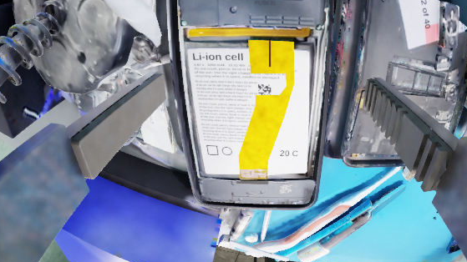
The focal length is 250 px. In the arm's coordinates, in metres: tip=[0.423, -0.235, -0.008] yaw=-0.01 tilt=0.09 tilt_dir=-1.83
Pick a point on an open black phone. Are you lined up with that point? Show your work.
Open black phone: pixel (261, 86)
Where the gripper would land: (267, 65)
Gap right in the image ≈ -0.003 m
Gap up in the image ≈ -0.011 m
Image right, in the arm's axes = (cos(yaw), sin(yaw)) = (cos(-0.01), sin(-0.01)) = (1.000, -0.010)
Image up, in the arm's axes = (-sin(yaw), cos(yaw)) = (0.010, 1.000)
Move = gap right × image right + gap up × image up = -0.003 × (1.000, -0.010) + (-0.011) × (0.010, 1.000) = (-0.003, -0.011) m
New position = tip + move = (0.423, -0.235) + (-0.003, -0.011) = (0.420, -0.246) m
Distance to move = √((-0.003)² + (-0.011)²) = 0.011 m
Lined up (within 0.02 m)? 0.011 < 0.02, so yes
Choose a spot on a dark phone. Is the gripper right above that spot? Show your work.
Dark phone: pixel (338, 103)
Where the gripper would land: (267, 65)
Gap right in the image ≈ 0.038 m
Gap up in the image ≈ -0.021 m
Image right, in the arm's axes = (cos(yaw), sin(yaw)) = (cos(-0.01), sin(-0.01)) = (1.000, -0.010)
Image up, in the arm's axes = (-sin(yaw), cos(yaw)) = (0.010, 1.000)
Move = gap right × image right + gap up × image up = 0.038 × (1.000, -0.010) + (-0.021) × (0.010, 1.000) = (0.038, -0.021) m
New position = tip + move = (0.423, -0.235) + (0.038, -0.021) = (0.461, -0.256) m
Distance to move = √(0.038² + (-0.021)²) = 0.043 m
Lined up (within 0.02 m)? 0.043 ≥ 0.02, so no
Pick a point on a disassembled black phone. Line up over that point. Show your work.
Disassembled black phone: pixel (403, 11)
Where the gripper would land: (267, 65)
Gap right in the image ≈ 0.067 m
Gap up in the image ≈ 0.033 m
Image right, in the arm's axes = (cos(yaw), sin(yaw)) = (cos(-0.01), sin(-0.01)) = (1.000, -0.010)
Image up, in the arm's axes = (-sin(yaw), cos(yaw)) = (0.010, 1.000)
Move = gap right × image right + gap up × image up = 0.067 × (1.000, -0.010) + 0.033 × (0.010, 1.000) = (0.067, 0.032) m
New position = tip + move = (0.423, -0.235) + (0.067, 0.032) = (0.490, -0.203) m
Distance to move = √(0.067² + 0.032²) = 0.074 m
Already lined up (within 0.02 m)? 0.074 ≥ 0.02, so no
